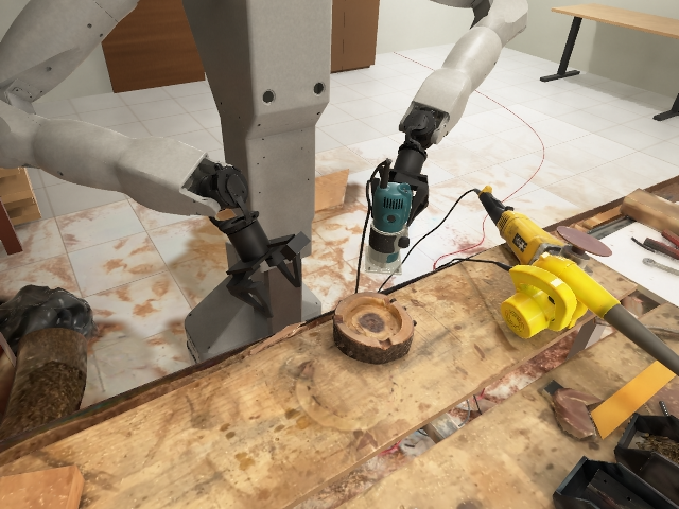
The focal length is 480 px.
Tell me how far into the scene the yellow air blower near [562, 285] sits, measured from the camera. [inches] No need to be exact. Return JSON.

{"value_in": 33}

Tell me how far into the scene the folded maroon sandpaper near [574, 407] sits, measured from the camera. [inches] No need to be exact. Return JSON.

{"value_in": 32}

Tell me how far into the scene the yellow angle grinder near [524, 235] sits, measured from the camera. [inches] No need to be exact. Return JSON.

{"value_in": 44}

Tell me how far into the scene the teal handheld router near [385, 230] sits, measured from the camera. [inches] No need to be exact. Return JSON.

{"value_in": 37}

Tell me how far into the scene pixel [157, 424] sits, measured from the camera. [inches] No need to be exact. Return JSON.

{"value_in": 30}

